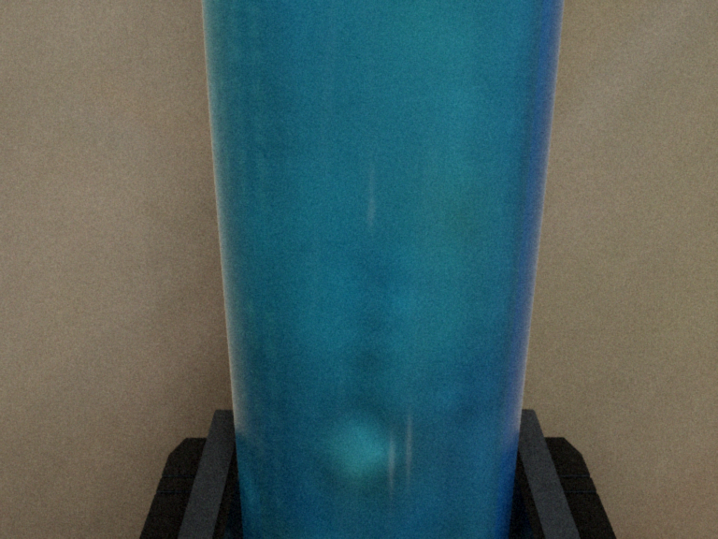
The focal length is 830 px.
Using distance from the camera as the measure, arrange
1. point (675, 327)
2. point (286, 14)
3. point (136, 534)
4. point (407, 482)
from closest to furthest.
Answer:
point (286, 14)
point (407, 482)
point (675, 327)
point (136, 534)

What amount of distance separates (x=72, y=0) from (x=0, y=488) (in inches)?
5.01

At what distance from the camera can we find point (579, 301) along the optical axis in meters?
0.196

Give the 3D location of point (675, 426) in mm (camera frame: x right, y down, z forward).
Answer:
(80, 39, 209)

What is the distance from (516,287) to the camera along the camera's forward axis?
0.110m

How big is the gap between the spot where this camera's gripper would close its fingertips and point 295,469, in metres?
0.039

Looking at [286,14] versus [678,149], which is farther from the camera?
[678,149]

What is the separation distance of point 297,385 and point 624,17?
111mm

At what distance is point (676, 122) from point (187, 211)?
10.9 cm

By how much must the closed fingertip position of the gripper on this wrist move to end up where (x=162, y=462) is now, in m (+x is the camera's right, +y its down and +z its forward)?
(-0.054, 0.014, 0.063)

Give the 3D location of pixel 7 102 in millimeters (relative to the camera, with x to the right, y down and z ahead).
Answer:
(-76, -36, 180)

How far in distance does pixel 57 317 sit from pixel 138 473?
0.047m

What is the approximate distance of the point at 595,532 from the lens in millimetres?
126

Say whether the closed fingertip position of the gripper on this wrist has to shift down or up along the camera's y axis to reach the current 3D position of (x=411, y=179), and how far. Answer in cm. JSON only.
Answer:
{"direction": "up", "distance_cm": 4.6}

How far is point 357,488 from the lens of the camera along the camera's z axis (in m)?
0.114

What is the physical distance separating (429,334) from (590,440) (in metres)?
0.123

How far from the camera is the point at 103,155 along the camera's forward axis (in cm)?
18.4

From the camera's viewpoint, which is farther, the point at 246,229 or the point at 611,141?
the point at 611,141

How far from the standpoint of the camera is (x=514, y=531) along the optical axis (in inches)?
5.28

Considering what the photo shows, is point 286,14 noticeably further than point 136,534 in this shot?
No

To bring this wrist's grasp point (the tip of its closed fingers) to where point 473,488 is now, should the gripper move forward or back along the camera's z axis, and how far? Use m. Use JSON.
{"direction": "back", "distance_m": 0.033}

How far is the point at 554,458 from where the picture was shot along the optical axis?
0.143 meters

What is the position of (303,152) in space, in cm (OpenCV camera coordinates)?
(-0.6, -1.4, 9.6)

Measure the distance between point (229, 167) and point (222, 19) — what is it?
0.060 feet

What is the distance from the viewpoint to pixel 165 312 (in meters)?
0.199

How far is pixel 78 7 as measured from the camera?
17.2 cm

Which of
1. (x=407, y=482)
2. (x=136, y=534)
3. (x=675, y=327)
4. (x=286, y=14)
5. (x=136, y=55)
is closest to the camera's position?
(x=286, y=14)
